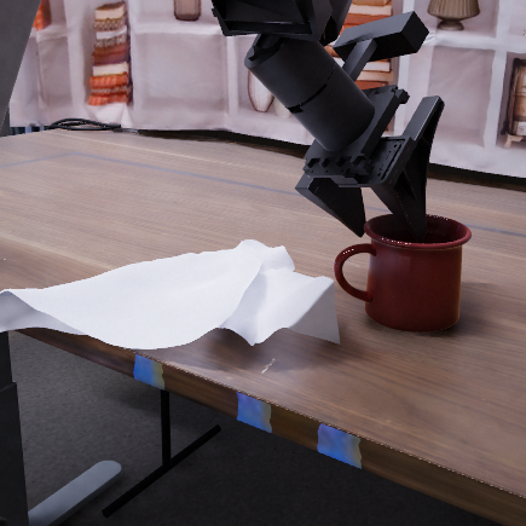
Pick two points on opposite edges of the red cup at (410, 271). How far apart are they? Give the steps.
Physical span ≈ 10.7 cm
Edge pixels: (335, 260), (460, 279)
Span in pixels = √((460 - 335)² + (279 - 260)²) = 126 px
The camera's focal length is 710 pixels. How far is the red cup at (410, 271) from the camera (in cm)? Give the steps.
Depth = focal length × physical span / span in pixels = 710 × 10.7 / 126 = 60.3 cm
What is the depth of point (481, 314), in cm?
63.4
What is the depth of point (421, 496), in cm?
170.6
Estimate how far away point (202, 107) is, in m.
1.353
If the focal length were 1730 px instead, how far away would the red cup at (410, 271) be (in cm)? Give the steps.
Depth = focal length × physical span / span in pixels = 1730 × 10.7 / 126 = 146.9 cm
